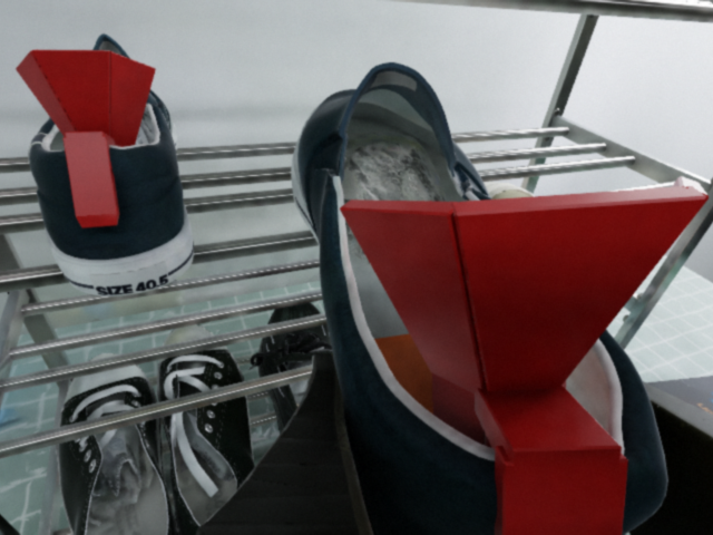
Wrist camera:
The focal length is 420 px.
1. Checking: how far is the heel guide located at (499, 330) from my camera right now? Write numbers in words.
six centimetres
2. How far is the heel guide located at (499, 330) located from the surface at (518, 94)? Write numbers in words.
eighty-one centimetres
3. Find which of the surface at (518, 94) and the surface at (222, 84) lies farther from the camera.
the surface at (518, 94)
4. Can you tell how far the surface at (514, 19) is from the camera? Write numbers in words.
sixty-six centimetres
5. I'd like the distance from the camera to the surface at (540, 56). Write numbers in words.
seventy-three centimetres
6. Seen from the camera, which is farther off, the surface at (93, 448) or the surface at (406, 447)?
the surface at (93, 448)
7. Estimate how far from the lens the surface at (233, 391) is. Write numbers in words.
thirty-four centimetres
8. The surface at (222, 84) from the surface at (93, 448), distance? Write numbers in words.
forty-five centimetres
